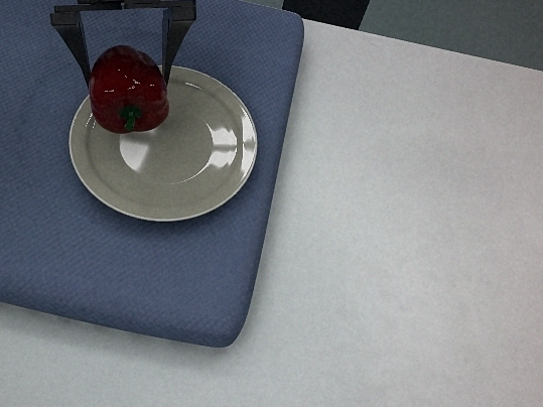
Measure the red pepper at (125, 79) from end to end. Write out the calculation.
Real size ≈ 8.7 cm
Edge pixels: (121, 44), (133, 131)
Size in pixels = √((133 − 121)² + (131 − 44)²) = 88 px
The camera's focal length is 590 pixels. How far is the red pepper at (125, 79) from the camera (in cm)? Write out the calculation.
Depth = focal length × real size / size in pixels = 590 × 8.7 / 88 = 58.3 cm
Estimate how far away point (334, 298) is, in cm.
61.4
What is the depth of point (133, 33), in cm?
70.5
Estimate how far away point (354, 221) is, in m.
0.661
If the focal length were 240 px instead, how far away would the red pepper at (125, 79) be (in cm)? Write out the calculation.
Depth = focal length × real size / size in pixels = 240 × 8.7 / 88 = 23.7 cm
